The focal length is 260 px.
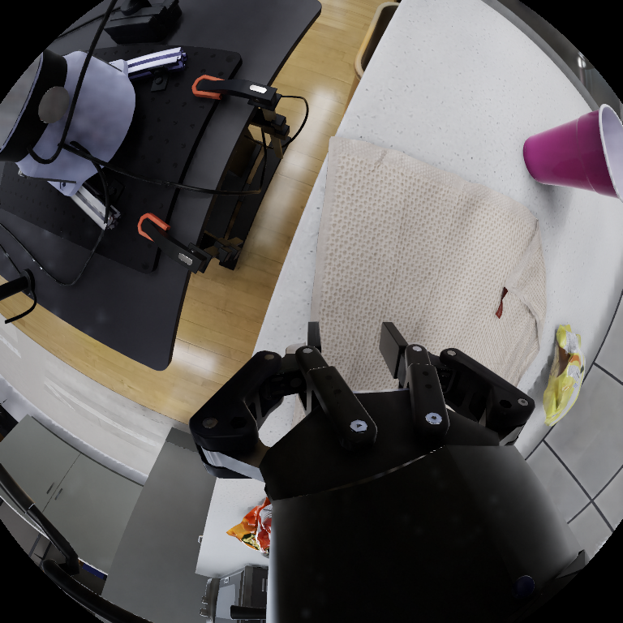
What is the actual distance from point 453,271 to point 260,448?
0.226 meters

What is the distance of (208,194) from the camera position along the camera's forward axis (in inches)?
10.34

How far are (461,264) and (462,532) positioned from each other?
24.4 centimetres

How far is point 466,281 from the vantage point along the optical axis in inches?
8.82

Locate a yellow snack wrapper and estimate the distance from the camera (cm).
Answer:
[564, 392], 21.4 cm

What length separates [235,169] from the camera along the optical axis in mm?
771

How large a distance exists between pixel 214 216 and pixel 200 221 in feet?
2.518

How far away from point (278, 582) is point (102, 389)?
75.26 inches

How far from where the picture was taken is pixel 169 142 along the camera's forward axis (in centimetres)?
22.3

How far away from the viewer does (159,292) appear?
29.9 cm

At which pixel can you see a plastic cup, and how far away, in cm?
(556, 162), 13.7 cm

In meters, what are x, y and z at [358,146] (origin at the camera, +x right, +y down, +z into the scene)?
(0.039, -0.136, 0.180)

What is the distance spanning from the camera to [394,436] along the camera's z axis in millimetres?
74

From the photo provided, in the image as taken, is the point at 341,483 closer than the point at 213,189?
Yes

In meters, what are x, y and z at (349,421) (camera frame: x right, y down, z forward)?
(0.012, 0.034, 0.074)

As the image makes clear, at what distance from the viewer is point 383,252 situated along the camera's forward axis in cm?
21.3

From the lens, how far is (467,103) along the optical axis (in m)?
0.164

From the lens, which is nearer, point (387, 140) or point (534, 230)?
point (387, 140)
